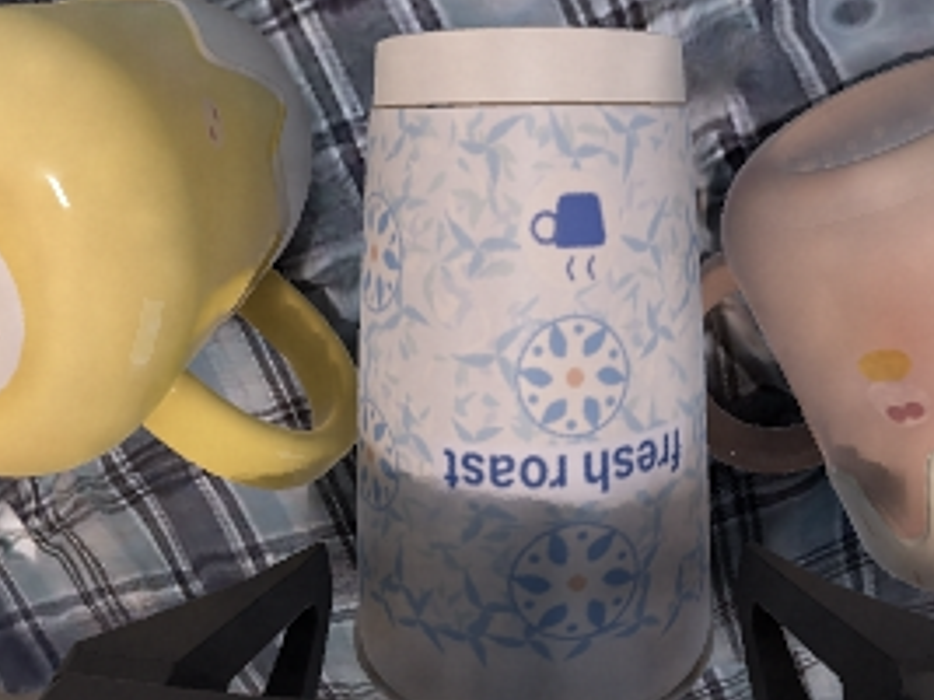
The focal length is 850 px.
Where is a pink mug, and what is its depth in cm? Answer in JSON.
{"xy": [918, 334], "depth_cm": 13.3}
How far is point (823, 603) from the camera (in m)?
0.129
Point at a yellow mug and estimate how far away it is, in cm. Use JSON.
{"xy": [85, 236], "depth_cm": 10.9}
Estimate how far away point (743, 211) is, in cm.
15.7
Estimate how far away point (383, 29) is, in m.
0.183
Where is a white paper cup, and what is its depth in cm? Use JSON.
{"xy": [564, 201], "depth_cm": 13.7}
